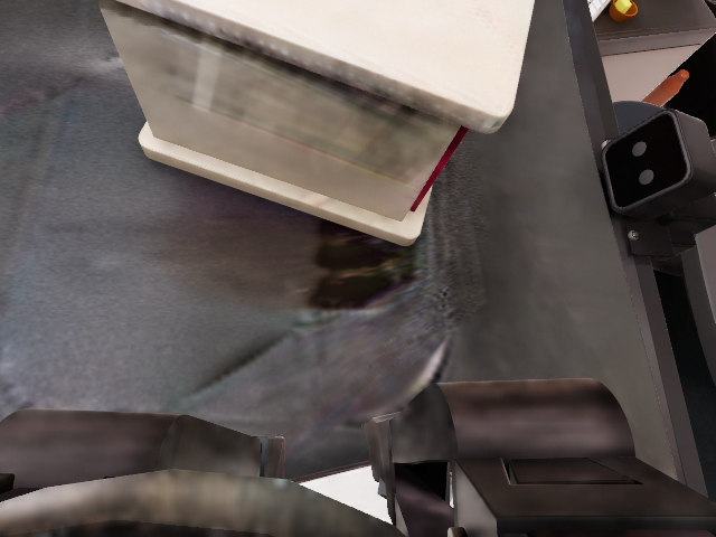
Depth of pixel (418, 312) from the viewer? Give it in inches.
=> 9.1
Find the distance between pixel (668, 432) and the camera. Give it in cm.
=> 24.0
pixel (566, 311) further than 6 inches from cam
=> yes
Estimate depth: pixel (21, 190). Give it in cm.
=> 21.7
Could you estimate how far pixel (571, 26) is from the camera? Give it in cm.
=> 33.4
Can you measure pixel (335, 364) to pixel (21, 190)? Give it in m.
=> 0.170
